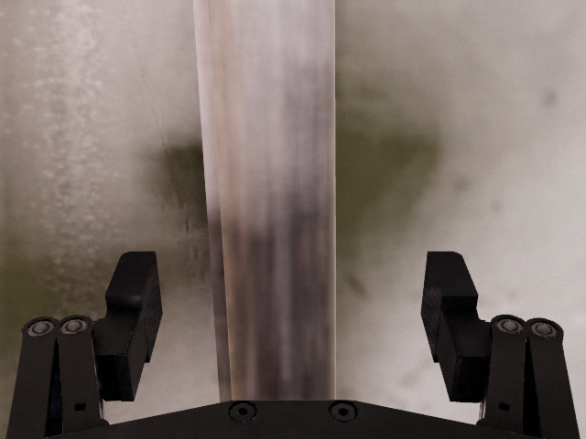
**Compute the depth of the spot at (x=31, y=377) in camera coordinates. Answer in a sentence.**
The picture puts the spot at (x=31, y=377) at a depth of 124 mm.

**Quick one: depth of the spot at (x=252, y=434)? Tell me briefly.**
The spot at (x=252, y=434) is at a depth of 108 mm.

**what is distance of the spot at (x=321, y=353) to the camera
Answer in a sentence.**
The distance from the camera to the spot at (x=321, y=353) is 192 mm.

